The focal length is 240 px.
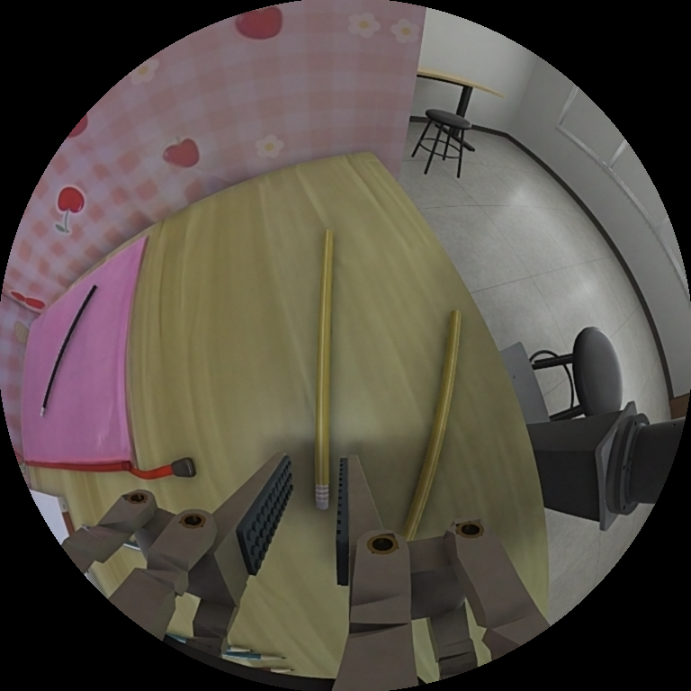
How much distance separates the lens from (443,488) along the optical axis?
119 millimetres

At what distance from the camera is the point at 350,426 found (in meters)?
0.132

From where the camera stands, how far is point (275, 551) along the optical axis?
0.344 ft

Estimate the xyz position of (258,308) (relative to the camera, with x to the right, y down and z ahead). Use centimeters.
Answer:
(-6.0, -2.6, 15.6)

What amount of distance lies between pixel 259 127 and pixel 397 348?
0.245m

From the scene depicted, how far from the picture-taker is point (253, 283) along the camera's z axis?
162 millimetres

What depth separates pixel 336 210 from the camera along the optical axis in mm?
184

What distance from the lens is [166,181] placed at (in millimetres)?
159

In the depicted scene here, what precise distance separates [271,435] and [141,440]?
11.0 centimetres

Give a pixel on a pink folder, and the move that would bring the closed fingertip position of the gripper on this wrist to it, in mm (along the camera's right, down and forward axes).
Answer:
[93, 367], offset (-226, -36, 43)

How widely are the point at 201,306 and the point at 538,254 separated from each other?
1781 millimetres

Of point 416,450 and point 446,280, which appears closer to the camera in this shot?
point 416,450

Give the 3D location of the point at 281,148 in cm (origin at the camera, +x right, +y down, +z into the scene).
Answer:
(-6.8, -20.7, 18.7)

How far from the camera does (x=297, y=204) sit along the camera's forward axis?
0.614 feet

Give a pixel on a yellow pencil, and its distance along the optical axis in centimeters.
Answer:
(320, 419), 12.6 centimeters

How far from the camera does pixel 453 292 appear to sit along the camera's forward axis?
0.161 m

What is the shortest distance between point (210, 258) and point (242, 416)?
13.3 cm

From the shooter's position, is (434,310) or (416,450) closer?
(416,450)

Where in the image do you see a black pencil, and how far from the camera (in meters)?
(78, 315), 0.149 meters

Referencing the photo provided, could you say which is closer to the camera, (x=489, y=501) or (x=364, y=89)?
(x=489, y=501)
